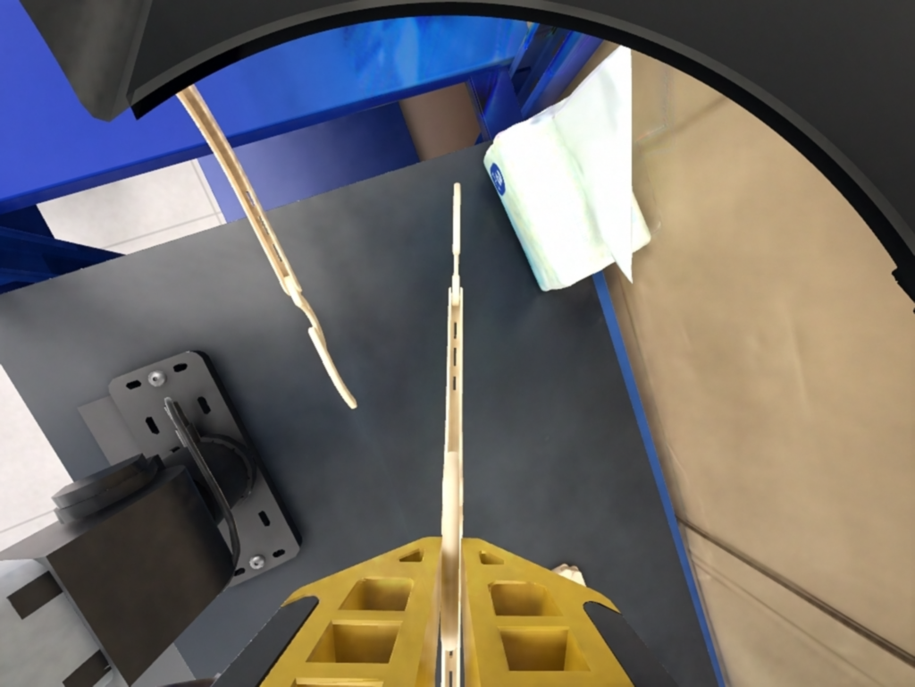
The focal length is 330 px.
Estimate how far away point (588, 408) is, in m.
0.346
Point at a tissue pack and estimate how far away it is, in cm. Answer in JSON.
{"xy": [589, 163], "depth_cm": 24.1}
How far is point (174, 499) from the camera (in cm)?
16.7
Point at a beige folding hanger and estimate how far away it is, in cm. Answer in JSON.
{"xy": [449, 509], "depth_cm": 8.2}
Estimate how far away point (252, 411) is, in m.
0.283
